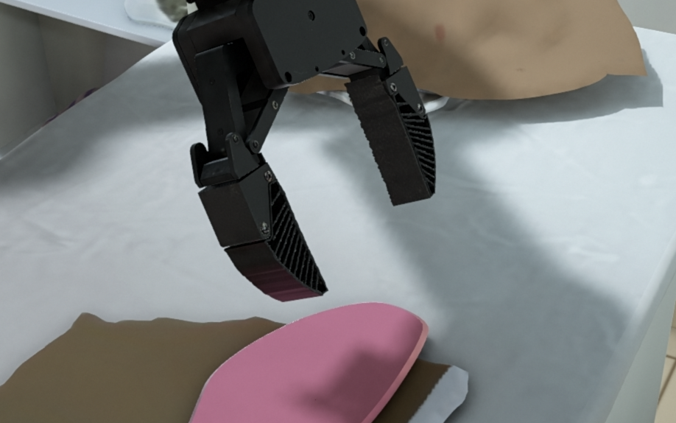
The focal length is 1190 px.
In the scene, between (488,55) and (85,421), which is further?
(488,55)

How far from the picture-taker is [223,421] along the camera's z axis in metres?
0.603

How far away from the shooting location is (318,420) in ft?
1.976

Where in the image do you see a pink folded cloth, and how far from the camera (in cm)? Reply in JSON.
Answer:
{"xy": [242, 415], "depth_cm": 60.7}

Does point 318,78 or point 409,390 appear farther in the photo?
point 318,78

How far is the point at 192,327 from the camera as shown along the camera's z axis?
2.227 feet

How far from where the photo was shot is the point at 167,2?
6.512 feet

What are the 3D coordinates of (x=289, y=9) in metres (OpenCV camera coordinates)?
(-0.023, -0.095, 0.562)

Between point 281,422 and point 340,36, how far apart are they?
0.195m

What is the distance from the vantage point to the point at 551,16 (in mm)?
915

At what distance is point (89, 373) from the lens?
0.646 meters

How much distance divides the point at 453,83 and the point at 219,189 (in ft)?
1.240

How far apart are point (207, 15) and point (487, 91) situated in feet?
1.164

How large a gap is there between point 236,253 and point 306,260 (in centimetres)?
3.3

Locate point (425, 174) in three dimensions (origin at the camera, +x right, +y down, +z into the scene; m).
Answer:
(0.048, -0.020, 0.652)

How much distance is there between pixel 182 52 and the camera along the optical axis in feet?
1.882

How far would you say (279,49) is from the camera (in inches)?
21.70

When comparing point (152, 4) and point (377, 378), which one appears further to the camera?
point (152, 4)
